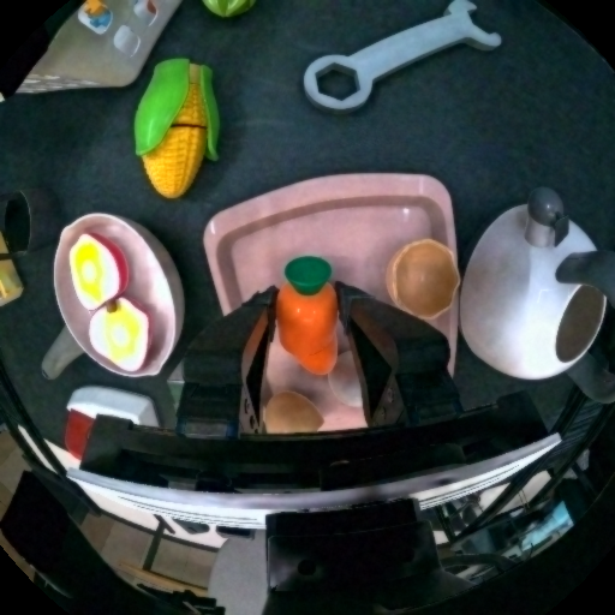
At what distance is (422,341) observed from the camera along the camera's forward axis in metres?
0.079

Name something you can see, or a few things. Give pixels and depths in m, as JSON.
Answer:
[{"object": "toy wrench", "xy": [402, 42], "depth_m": 0.096}, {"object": "green corn husk", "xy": [169, 85], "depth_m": 0.086}, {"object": "white kettle", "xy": [523, 260], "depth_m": 0.109}, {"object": "metal biscuit cutter", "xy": [24, 219], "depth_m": 0.135}]

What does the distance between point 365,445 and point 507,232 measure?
0.462 feet

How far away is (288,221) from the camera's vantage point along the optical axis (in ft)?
0.493

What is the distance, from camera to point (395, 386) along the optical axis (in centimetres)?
7.8

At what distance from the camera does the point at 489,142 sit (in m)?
0.126

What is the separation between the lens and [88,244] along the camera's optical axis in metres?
0.133

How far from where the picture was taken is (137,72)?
0.102 metres

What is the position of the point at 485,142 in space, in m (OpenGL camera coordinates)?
(0.118, 0.110, -0.126)

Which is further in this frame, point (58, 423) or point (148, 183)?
point (58, 423)

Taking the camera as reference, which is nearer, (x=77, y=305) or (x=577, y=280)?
(x=577, y=280)

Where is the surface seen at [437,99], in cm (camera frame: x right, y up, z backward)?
(8.2, 13.1, -11.8)

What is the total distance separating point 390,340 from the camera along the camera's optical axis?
0.082m

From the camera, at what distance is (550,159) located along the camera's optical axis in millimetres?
122

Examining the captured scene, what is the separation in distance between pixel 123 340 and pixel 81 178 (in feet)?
0.434

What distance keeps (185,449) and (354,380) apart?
0.120 metres

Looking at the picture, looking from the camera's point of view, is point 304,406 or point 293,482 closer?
point 293,482

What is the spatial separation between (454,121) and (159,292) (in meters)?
0.229
